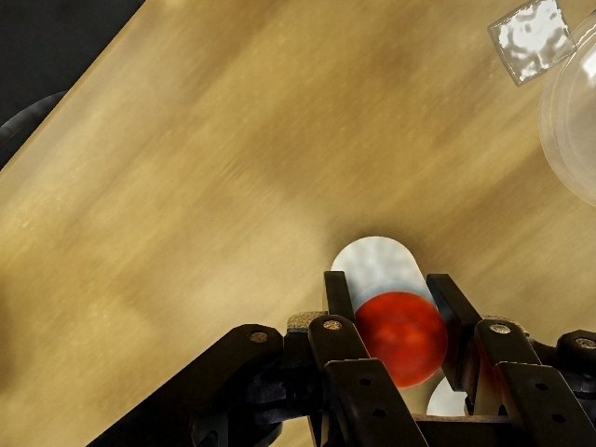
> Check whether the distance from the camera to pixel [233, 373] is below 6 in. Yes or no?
yes
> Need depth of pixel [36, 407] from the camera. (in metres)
The estimated depth of pixel [36, 407] from the camera is 0.222 m.
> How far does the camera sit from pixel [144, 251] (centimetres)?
Pixel [144, 251] sits 20.0 cm from the camera.
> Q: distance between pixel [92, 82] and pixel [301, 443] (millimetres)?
As the crow flies, pixel [92, 82] to pixel [301, 443] is 183 mm.
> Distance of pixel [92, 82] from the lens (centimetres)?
Looking through the camera, pixel [92, 82] is about 18.1 cm away.
